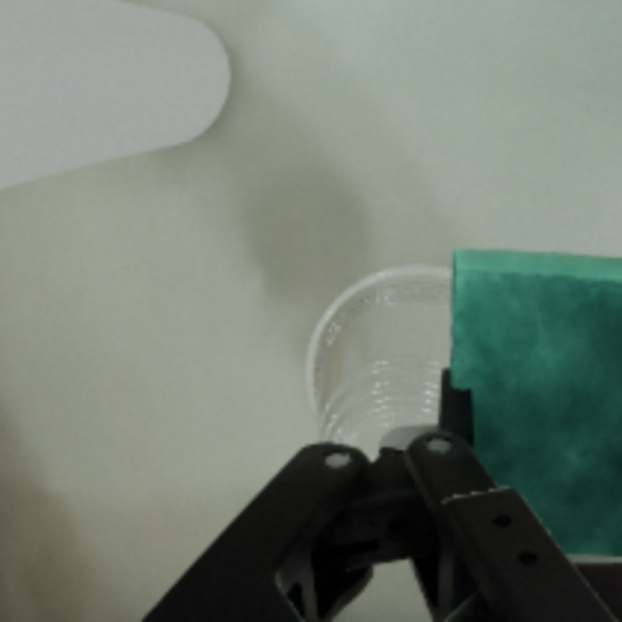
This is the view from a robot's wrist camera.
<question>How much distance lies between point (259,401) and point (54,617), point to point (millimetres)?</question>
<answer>228 millimetres</answer>
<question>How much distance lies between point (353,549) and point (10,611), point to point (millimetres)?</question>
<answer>382 millimetres</answer>
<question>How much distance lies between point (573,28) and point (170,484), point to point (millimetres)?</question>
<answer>273 millimetres</answer>
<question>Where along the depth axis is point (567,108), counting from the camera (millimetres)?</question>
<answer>230 millimetres</answer>
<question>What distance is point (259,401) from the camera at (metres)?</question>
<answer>0.297 metres</answer>
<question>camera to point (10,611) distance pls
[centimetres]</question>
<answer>39.3 centimetres</answer>
